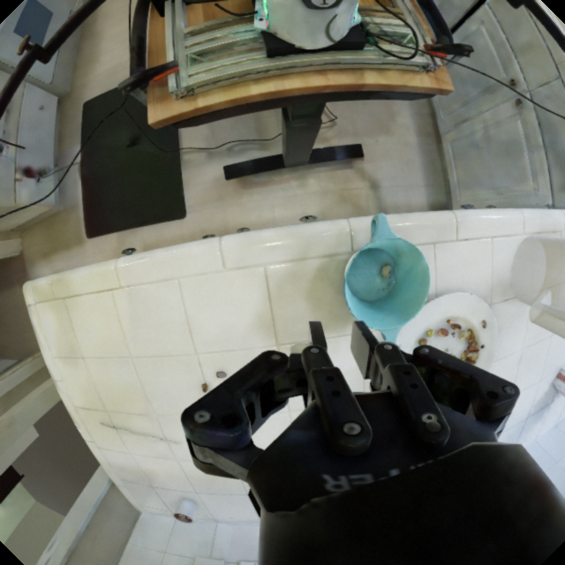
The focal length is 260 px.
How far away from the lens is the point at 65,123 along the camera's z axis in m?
1.06

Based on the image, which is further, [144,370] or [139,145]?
[139,145]

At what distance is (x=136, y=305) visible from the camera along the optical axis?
324 mm

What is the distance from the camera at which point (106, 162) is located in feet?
3.71

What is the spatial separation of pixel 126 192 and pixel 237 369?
4.161 feet

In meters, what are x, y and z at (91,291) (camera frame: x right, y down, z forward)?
(-0.284, 0.014, 0.321)

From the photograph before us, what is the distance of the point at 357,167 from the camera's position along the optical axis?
1.15m

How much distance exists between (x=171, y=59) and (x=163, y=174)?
3.070 feet

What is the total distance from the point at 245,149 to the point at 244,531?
1407 millimetres

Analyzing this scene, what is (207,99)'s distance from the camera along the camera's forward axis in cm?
37.3

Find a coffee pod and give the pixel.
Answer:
(187,516)

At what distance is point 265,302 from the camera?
1.054 feet

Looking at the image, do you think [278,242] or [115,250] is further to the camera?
[115,250]

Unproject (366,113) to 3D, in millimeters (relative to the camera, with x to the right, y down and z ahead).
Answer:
(423, -848, 1090)

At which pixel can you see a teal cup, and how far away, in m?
(389, 296), 0.308 m

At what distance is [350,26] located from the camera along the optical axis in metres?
0.28

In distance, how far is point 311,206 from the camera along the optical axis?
46.92 inches

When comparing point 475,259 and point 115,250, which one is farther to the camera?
point 115,250

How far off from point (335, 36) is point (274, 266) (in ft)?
1.25
